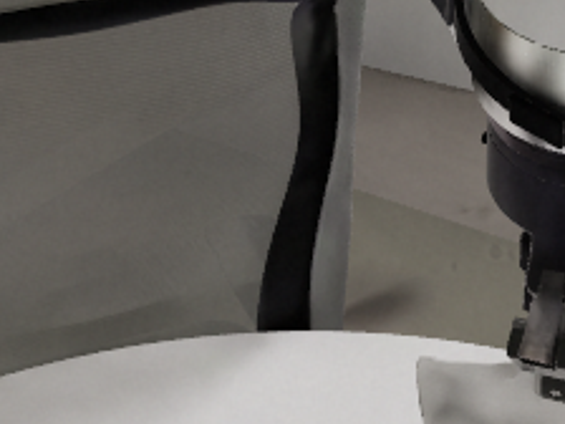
<question>If you stretched a string from the point at (533, 177) straight to the point at (457, 372), how long would it be in cm? A rough figure will do. Tell me briefly.</question>
<answer>They're about 18 centimetres apart.</answer>
<question>Which is nearer to the camera, would you say: the point at (245, 417) or the point at (170, 6)? Tell me briefly.</question>
<answer>It looks like the point at (170, 6) is nearer.</answer>
<question>Depth estimate for the point at (533, 177), please. Answer in cm. A rough figure will do. Tell me briefly.</question>
<answer>Its depth is about 56 centimetres.</answer>
<question>How far are the point at (321, 112) and the point at (379, 268) from each other in cm? A rough figure will do. Tell me briefly.</question>
<answer>Somewhere around 153 centimetres.</answer>
<question>Taking 50 centimetres as the threshold, is the point at (321, 112) beyond it from the camera?</question>
<answer>Yes</answer>
<question>How far does the camera sit from the point at (379, 268) in cm? A rough figure will do. Tell me briefly.</question>
<answer>261 centimetres or so.</answer>
